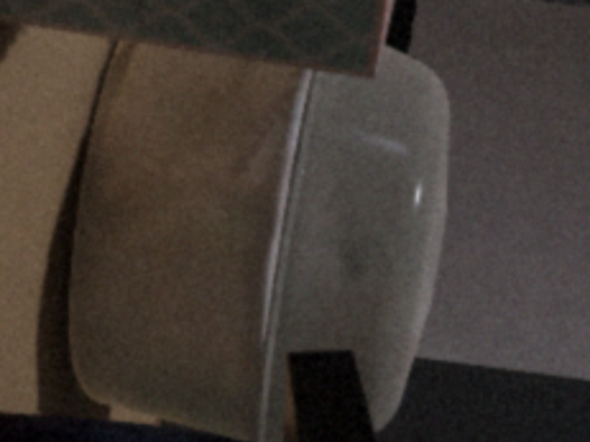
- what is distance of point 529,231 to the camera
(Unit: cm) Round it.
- 172cm
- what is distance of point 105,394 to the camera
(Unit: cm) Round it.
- 68cm
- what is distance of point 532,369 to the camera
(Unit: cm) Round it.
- 146cm
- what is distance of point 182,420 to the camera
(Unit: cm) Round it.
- 69cm
